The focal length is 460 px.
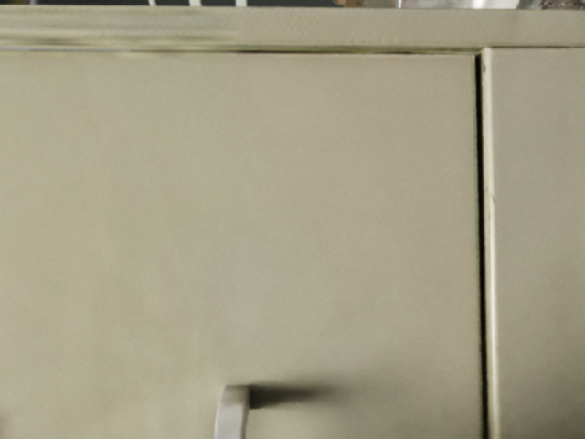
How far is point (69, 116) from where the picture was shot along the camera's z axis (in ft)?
0.565

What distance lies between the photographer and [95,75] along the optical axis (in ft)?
0.568

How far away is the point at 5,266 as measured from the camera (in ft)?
0.556

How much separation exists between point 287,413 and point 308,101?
0.118 metres

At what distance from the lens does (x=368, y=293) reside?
174 mm

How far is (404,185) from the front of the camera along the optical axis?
6.94 inches

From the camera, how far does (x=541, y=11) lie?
17.6cm

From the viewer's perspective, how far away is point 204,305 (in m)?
0.172

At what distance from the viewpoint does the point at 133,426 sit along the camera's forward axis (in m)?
0.169

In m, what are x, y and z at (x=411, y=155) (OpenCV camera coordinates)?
(0.046, -0.024, 0.177)

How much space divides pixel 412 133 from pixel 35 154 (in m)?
0.142

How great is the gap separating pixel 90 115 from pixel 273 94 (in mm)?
69

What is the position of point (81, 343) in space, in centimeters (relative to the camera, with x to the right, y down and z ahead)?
(-7.7, 4.6, 16.9)

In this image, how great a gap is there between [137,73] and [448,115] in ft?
0.393

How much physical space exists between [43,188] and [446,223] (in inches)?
5.99

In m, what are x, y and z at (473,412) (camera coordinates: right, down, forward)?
(0.069, 0.073, 0.174)

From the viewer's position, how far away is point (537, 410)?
171 millimetres

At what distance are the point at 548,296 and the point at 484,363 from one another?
0.114 ft
